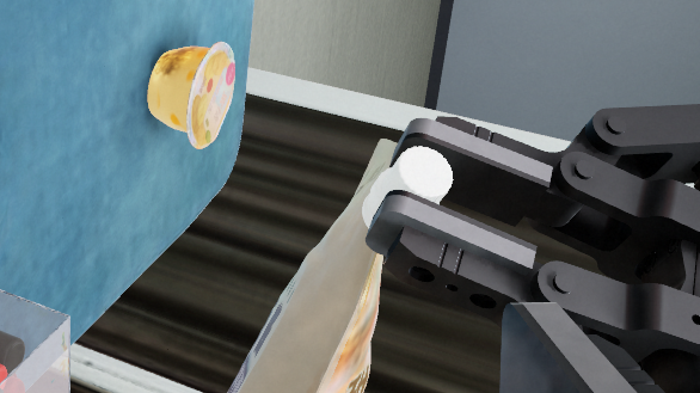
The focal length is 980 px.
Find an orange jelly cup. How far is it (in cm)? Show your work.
Position in the image: (203, 104)
Edge pixels: (174, 128), (207, 47)
Apparent size = sqrt((207 - 174)^2 + (128 - 47)^2) = 87 px
Real size: about 7.2 cm
Distance from the camera = focal length * real size / apparent size = 980 * 7.2 / 87 = 81.1 cm
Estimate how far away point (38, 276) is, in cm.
70.3
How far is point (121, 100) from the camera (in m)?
0.761
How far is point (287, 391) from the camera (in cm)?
26.0
